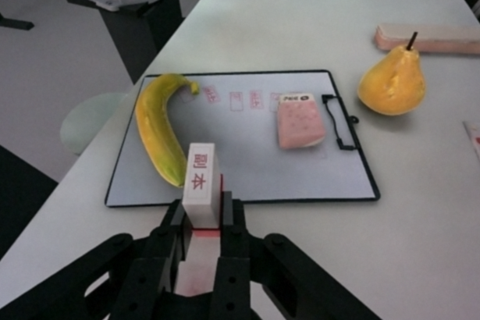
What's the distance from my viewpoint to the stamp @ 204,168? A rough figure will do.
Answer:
Roughly 11 centimetres.
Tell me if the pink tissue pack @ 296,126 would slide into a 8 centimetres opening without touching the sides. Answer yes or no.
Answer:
Yes.
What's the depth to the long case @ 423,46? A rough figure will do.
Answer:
Roughly 40 centimetres.
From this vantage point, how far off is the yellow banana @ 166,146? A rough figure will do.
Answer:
Roughly 25 centimetres.
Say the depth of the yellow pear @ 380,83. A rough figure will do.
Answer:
Roughly 29 centimetres.
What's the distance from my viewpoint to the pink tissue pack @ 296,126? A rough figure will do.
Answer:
Roughly 28 centimetres.
